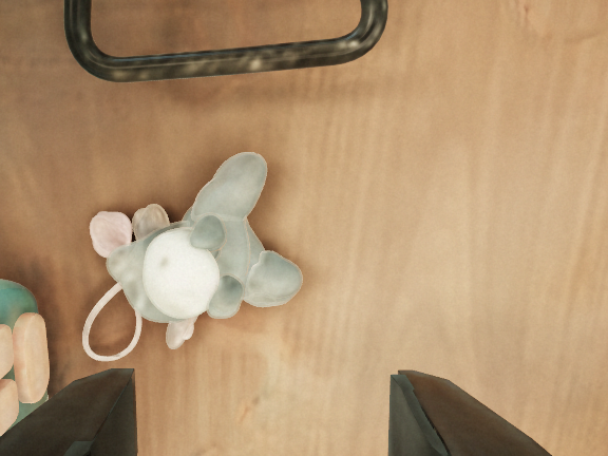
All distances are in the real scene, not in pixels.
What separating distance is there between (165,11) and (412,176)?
0.12 m

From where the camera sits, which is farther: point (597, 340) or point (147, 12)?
point (597, 340)

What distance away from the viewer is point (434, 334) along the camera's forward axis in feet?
0.75

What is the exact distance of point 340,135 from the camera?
0.684 ft

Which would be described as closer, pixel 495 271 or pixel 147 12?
pixel 147 12

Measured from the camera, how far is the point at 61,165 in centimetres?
20.8

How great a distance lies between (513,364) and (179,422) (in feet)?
0.50

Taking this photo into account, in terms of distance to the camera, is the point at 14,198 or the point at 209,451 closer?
the point at 14,198

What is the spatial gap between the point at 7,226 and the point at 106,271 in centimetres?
4.5

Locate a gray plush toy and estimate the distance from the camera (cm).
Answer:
(167,261), 17.7 cm

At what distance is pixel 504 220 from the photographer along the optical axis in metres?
0.22

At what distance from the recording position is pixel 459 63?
0.20m

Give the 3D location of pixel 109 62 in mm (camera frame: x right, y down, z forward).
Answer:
(-61, -52, 159)

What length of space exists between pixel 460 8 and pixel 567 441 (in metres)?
0.19

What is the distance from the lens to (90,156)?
207mm

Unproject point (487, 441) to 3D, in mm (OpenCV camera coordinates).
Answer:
(27, 32, 79)

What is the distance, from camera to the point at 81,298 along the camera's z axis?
0.725 feet

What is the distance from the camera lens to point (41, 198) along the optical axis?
0.692 ft
